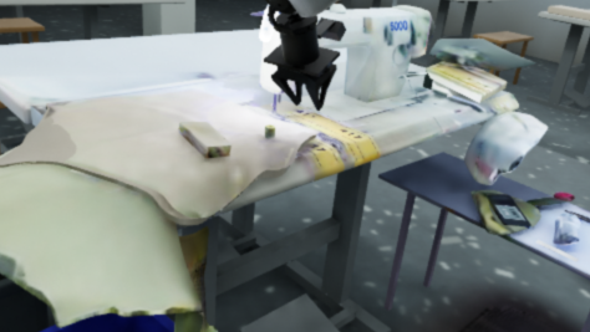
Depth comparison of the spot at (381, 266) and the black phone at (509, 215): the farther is the spot at (381, 266).
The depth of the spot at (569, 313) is 181 centimetres.
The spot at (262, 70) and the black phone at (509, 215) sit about 76 centimetres from each other.
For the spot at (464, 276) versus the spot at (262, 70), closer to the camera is the spot at (262, 70).
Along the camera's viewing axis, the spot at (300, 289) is 181 centimetres out.
